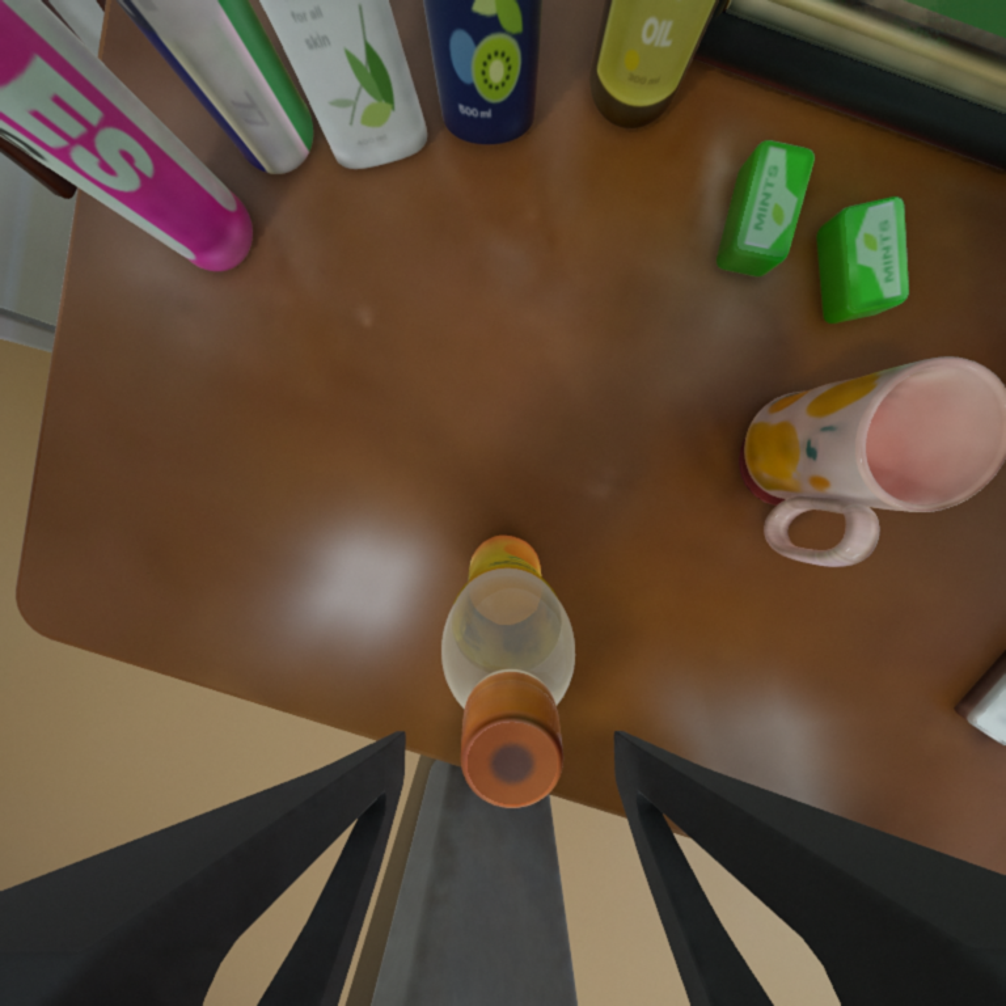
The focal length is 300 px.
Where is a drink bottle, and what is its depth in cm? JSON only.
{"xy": [478, 638], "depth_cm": 12.1}
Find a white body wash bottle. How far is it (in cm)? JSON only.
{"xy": [351, 66], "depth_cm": 19.3}
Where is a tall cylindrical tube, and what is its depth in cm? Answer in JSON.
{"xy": [56, 125], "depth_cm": 16.0}
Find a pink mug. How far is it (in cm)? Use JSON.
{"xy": [928, 411], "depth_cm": 21.4}
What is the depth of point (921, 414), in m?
0.217
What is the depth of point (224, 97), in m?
0.206
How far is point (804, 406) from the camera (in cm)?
22.7
